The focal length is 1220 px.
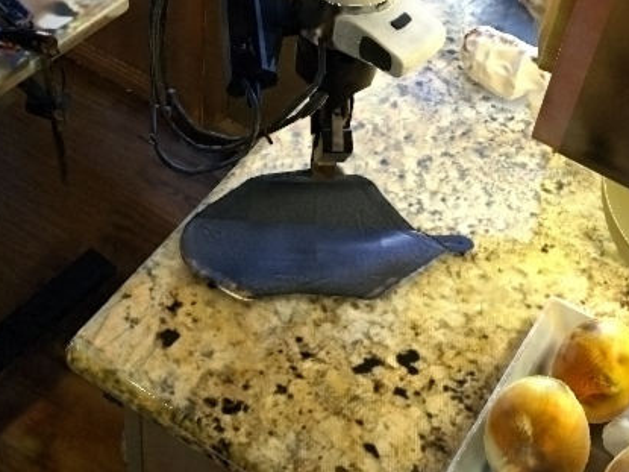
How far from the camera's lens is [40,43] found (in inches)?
61.18

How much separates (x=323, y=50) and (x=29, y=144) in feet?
5.267

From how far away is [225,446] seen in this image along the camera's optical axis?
1078mm

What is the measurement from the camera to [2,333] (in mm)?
2095

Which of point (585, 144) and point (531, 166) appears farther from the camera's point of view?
point (531, 166)

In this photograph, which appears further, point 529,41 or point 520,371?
point 529,41

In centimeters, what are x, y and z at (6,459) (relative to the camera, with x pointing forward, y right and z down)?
(204.9, -51.6, 37.4)

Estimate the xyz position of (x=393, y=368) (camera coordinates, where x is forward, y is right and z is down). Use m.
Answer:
(1.145, 0.074, 0.124)

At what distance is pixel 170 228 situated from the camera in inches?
94.07

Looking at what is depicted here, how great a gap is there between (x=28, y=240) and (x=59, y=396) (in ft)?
1.167

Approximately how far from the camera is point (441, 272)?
48.12 inches

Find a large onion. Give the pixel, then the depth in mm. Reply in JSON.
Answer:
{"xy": [546, 448], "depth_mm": 1011}

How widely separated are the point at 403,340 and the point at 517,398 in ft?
0.533

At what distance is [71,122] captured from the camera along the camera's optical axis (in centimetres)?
254.0

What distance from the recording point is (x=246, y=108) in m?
2.302

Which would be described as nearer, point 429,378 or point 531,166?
point 429,378

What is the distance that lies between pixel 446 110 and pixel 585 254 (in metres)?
0.236

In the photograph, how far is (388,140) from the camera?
52.34 inches
